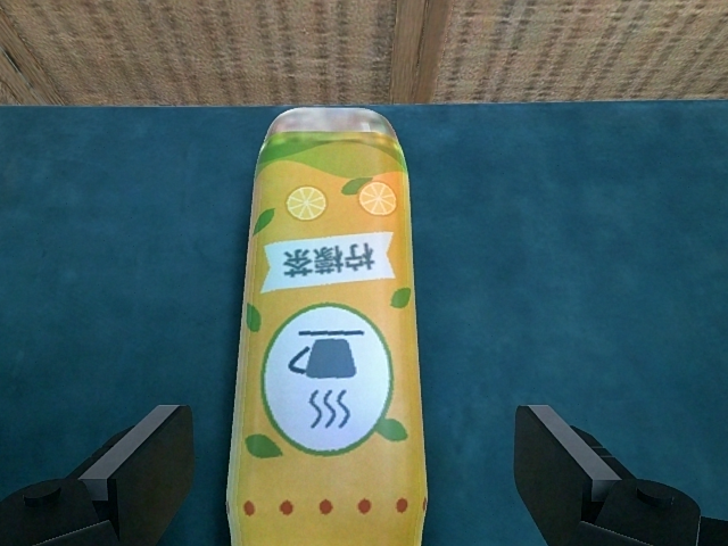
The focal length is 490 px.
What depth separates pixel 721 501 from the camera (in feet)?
0.634

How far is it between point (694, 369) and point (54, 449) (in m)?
0.267

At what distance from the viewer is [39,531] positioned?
0.069 meters

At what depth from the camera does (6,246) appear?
0.749 feet

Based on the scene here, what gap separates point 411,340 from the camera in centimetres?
15.9

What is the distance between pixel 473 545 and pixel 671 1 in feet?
1.939

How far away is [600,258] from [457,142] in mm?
91

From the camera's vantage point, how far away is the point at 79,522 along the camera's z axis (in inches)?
2.80

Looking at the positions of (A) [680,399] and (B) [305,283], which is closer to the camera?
(B) [305,283]

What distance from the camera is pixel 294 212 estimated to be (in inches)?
6.72

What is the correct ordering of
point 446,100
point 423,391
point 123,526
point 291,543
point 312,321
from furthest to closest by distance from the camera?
point 446,100 > point 423,391 > point 312,321 > point 291,543 > point 123,526

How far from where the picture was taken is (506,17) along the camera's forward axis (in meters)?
0.528

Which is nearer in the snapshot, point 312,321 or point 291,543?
point 291,543

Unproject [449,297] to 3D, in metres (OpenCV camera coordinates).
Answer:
(0.039, 0.011, 0.224)

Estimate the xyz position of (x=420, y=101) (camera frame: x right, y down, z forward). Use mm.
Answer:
(72, -218, 628)

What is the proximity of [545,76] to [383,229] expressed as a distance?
0.541 meters

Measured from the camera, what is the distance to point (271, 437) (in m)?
0.141
